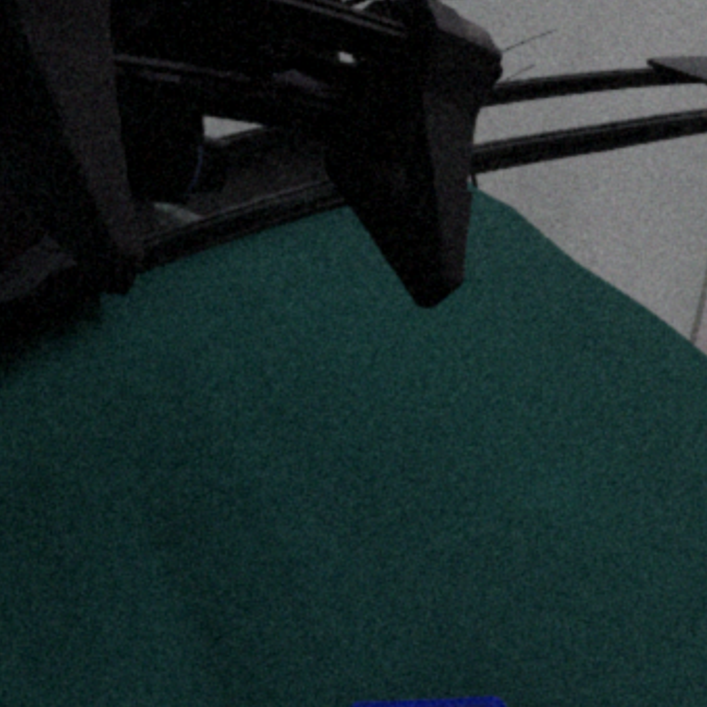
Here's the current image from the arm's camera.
[request] How far is the surface at (122, 69) from where the picture was taken? (in m) Return JSON.
[reply] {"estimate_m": 0.164}
[request] Check which of the surface at (107, 165) and the surface at (470, 572) is farther from the camera. Return JSON.
[reply] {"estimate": "surface at (470, 572)"}
[request] So how far away from us is the surface at (420, 534) in this picture? (in m) Return JSON.
[reply] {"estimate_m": 0.240}
[request] If I drew a straight line from the surface at (420, 534) to the surface at (491, 593), how long would it be? (in m) Return JSON.
[reply] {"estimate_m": 0.035}
[request] From where this photo was taken, how far away is the surface at (491, 593)? (in m) Return JSON.
[reply] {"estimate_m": 0.217}
